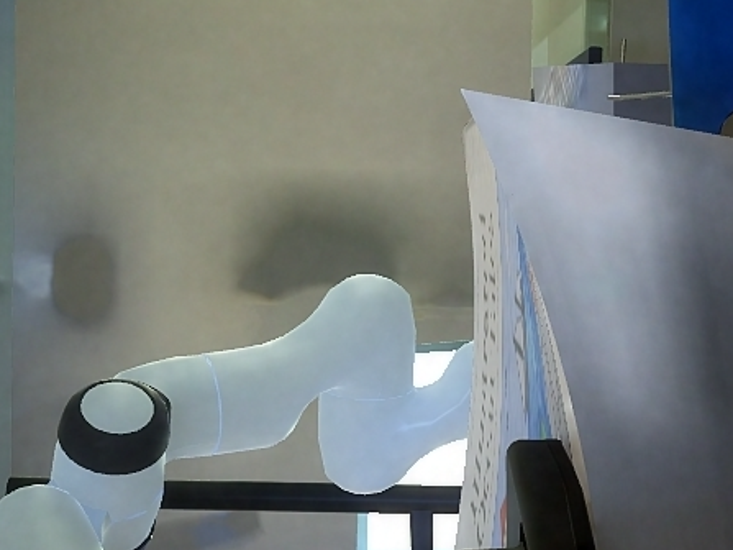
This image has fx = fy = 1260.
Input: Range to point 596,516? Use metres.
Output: 0.139
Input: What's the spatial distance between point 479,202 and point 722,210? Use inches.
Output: 6.8
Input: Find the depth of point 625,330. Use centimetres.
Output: 13.6
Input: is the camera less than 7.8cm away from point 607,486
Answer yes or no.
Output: No.
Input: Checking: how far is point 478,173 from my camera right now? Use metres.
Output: 0.303
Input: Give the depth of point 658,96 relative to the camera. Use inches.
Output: 33.9
